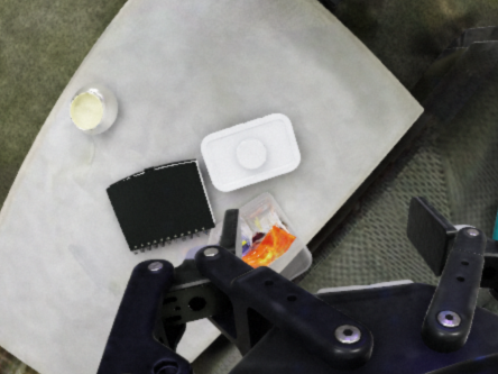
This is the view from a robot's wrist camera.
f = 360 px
Give the distance from the end effector fingertips to the point at (283, 139).
A: 0.135 m B: 0.074 m C: 0.442 m D: 0.244 m
=> C
